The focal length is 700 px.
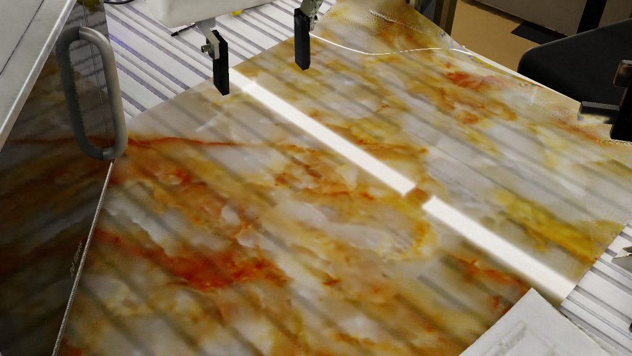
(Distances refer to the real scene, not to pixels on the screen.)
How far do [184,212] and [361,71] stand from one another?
1.326ft

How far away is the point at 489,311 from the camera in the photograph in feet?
2.479

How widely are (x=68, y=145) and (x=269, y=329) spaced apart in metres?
0.272

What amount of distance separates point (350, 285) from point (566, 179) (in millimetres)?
352

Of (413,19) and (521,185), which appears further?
(413,19)

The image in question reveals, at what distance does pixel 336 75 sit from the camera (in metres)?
1.096

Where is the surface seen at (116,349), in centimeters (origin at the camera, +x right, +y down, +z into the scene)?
(-19.9, 17.0, 69.9)

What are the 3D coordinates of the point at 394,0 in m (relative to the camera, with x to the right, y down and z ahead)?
(0.132, -0.298, 1.185)

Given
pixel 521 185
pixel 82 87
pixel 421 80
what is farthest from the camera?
pixel 421 80

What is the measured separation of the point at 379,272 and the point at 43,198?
0.369 m

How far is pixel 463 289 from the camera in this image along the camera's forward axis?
0.778m

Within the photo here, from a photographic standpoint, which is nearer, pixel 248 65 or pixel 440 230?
pixel 440 230

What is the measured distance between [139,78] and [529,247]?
2.032 ft

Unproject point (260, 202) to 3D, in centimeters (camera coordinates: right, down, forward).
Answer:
(-6.9, 3.0, 86.9)

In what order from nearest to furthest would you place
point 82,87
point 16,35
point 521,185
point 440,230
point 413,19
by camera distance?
point 16,35, point 82,87, point 440,230, point 521,185, point 413,19

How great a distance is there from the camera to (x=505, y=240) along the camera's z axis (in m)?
0.839

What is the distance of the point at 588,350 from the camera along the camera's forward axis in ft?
2.325

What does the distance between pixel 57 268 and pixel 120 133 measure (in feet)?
0.643

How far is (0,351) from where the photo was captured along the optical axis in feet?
1.707

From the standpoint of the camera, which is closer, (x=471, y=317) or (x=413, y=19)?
(x=471, y=317)

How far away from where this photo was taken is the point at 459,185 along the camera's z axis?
910mm

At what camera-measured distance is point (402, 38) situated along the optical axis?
1169mm

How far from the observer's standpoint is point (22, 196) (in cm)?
56.0
